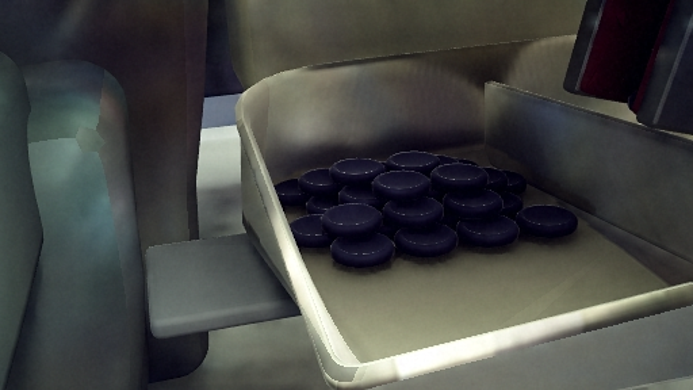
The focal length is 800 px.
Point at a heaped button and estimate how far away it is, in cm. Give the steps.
Location: (386, 188)
Edge pixels: (372, 186), (430, 186)
Apparent size = 430 − 372 = 58 px
True size ≈ 1.4 cm
Depth = focal length × true size ÷ apparent size = 800 × 1.4 ÷ 58 = 19.3 cm
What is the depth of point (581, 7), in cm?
25.0
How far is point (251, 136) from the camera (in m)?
0.176
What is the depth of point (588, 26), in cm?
15.9
